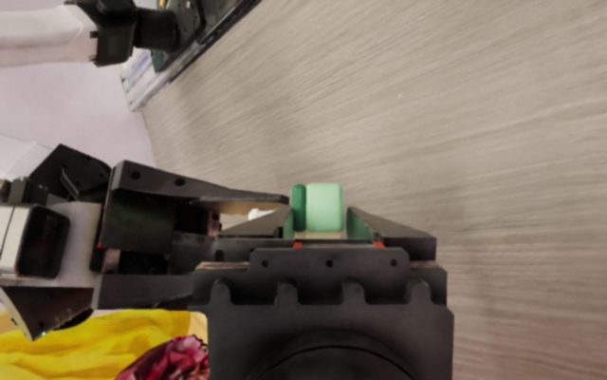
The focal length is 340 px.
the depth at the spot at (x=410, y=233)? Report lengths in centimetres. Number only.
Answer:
12.8
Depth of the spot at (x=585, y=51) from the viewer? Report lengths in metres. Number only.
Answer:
0.228
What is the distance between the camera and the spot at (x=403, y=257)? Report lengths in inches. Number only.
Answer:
4.2
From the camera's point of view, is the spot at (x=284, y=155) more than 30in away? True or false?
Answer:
False.
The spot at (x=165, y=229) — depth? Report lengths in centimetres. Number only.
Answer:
26.4
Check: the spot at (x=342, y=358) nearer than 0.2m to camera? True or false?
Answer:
True.
